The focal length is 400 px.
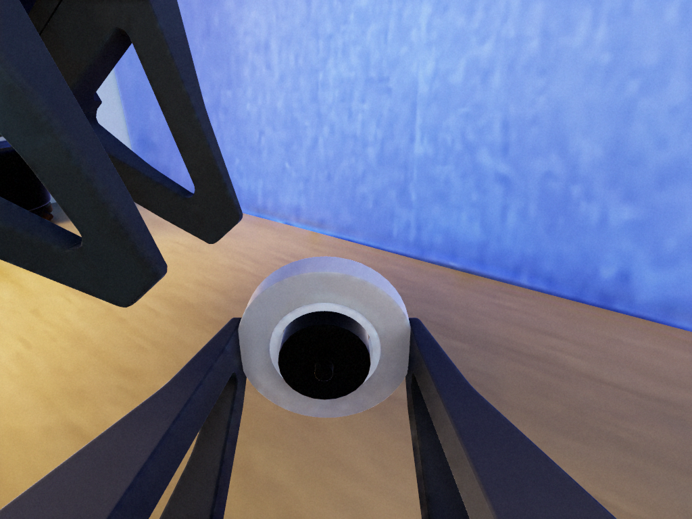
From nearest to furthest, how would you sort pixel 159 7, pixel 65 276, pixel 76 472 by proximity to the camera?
pixel 76 472
pixel 65 276
pixel 159 7

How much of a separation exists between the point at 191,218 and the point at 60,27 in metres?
0.062

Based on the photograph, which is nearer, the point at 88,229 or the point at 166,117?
the point at 88,229

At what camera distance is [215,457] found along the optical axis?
3.87 inches

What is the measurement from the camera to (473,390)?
81 mm

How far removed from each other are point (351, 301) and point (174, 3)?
99mm

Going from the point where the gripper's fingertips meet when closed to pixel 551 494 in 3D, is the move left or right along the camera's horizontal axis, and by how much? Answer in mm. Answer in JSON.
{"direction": "right", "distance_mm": 35}

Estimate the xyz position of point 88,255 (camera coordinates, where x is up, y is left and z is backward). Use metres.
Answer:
(0.001, 0.051, -0.081)

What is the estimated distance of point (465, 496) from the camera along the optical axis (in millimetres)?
66

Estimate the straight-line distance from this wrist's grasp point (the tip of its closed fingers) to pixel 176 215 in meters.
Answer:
0.058

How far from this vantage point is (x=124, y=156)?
125 mm

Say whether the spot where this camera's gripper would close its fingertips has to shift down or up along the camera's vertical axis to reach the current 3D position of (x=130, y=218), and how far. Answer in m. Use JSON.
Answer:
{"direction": "up", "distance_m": 0.029}

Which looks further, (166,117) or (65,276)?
(166,117)

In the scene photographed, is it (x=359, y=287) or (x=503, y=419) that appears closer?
(x=503, y=419)

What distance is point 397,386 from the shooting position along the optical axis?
0.116m

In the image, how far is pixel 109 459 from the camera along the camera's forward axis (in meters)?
0.063

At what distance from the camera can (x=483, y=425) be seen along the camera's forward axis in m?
0.071

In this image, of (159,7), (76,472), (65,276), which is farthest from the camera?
(159,7)

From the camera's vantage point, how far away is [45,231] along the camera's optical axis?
8.2cm

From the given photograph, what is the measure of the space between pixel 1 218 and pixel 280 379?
0.074 m

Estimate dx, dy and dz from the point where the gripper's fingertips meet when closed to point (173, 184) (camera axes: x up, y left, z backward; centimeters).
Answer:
(4.5, 4.8, -0.7)

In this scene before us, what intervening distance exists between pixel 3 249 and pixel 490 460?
0.099 meters

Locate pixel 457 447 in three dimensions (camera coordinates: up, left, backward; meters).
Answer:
(-0.032, -0.019, -0.069)

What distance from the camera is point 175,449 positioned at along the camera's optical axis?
0.237 ft

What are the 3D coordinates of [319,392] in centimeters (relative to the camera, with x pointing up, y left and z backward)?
(-3.7, 0.7, -11.1)

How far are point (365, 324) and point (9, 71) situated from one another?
0.086 meters

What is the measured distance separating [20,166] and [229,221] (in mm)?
620
